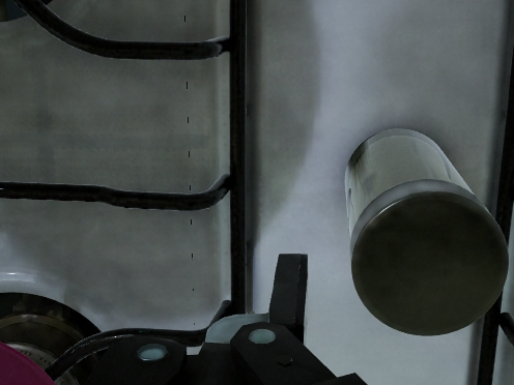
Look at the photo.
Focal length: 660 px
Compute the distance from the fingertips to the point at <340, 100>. 11.3 centimeters.
